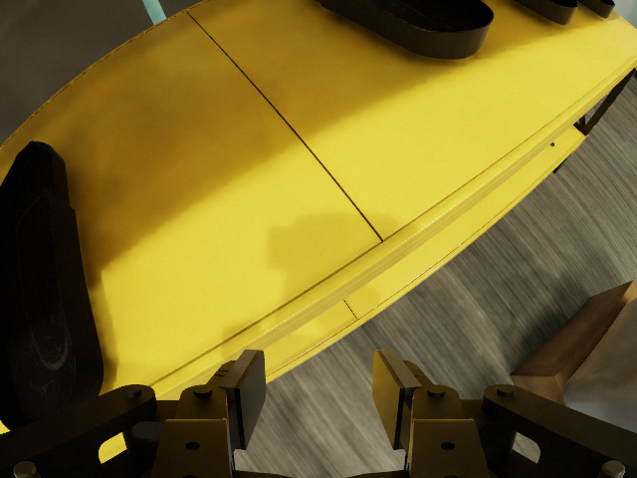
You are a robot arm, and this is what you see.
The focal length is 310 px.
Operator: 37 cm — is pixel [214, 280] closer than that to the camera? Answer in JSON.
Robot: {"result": true}
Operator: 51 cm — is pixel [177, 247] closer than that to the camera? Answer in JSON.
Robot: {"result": true}
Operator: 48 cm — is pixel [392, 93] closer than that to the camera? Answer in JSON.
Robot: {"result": true}
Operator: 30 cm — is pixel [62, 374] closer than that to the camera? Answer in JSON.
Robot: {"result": true}
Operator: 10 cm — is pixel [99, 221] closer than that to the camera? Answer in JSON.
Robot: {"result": false}
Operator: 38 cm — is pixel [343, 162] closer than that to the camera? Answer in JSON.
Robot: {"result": true}
